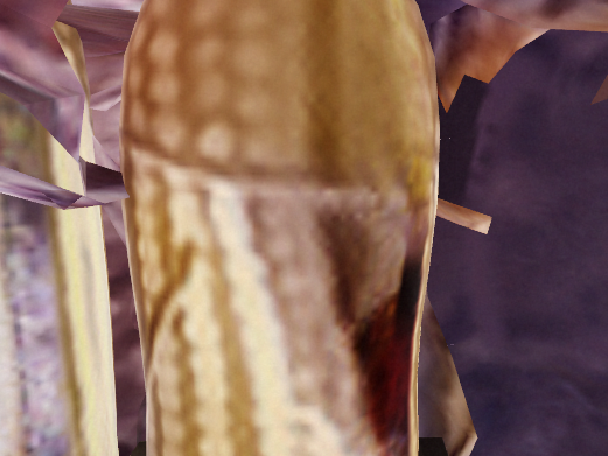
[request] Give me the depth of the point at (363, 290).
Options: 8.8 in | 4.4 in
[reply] 4.4 in
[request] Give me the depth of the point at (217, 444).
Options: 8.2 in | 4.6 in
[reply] 4.6 in
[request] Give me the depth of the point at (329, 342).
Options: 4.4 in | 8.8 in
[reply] 4.4 in
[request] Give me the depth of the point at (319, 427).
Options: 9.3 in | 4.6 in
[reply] 4.6 in
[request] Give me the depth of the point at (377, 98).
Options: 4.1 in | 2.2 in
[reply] 4.1 in
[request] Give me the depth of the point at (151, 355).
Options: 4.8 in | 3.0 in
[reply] 4.8 in
